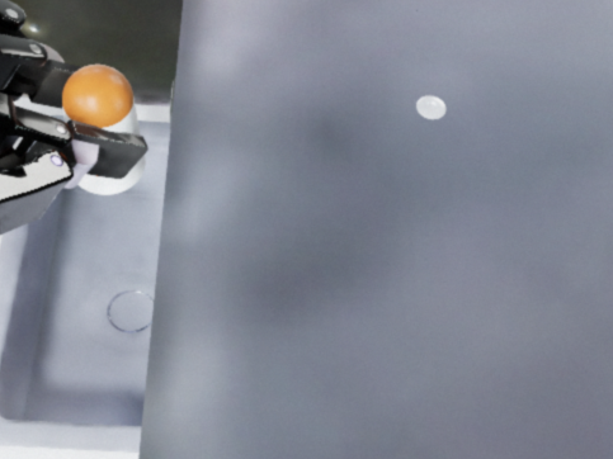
The white bottle located at (107, 103) sits 33.8 cm from the camera.
Pixel (66, 237) has a depth from the camera of 67.5 cm.
From the viewpoint of this photo, pixel (104, 368) is 62.4 cm away.
Measured from the camera, pixel (109, 150) is 34.8 cm away.
The scene depth at pixel (104, 241) is 67.7 cm.
In this image, the depth of pixel (92, 331) is roughly 63.6 cm.
